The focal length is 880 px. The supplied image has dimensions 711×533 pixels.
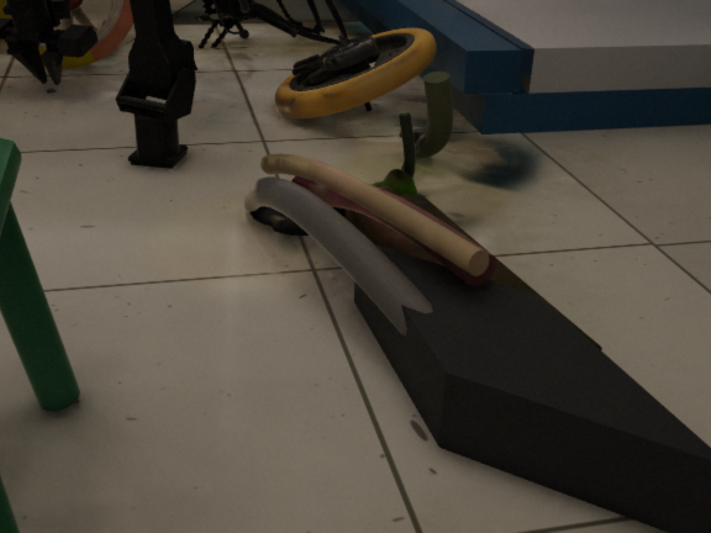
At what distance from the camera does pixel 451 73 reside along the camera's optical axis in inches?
53.83

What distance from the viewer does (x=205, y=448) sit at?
675 mm

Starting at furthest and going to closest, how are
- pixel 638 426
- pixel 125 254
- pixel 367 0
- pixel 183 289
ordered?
pixel 367 0 → pixel 125 254 → pixel 183 289 → pixel 638 426

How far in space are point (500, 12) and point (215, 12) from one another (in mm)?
571

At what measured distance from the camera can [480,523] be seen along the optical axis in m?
0.614

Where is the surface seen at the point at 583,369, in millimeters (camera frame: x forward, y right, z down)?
(660, 171, 78)

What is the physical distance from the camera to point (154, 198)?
3.595 feet

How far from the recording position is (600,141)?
134.7 cm

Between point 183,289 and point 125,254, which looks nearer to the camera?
point 183,289

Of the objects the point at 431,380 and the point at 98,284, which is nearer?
the point at 431,380

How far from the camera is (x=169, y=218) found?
1042 mm

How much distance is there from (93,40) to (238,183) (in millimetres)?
447

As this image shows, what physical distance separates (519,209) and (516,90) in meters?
0.307

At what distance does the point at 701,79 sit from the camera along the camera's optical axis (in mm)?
1401

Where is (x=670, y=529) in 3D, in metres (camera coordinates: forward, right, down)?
(0.609, 0.219, 0.183)

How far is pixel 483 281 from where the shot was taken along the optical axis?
0.768m

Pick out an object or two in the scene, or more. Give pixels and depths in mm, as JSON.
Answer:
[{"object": "yellow tire wheel", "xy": [415, 48], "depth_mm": 1319}, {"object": "dark grey block", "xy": [578, 421], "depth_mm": 611}, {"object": "beige curved rod", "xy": [391, 210], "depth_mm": 809}, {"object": "grey curved strip", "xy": [306, 210], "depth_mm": 851}]

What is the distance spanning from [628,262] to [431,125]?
12.66 inches
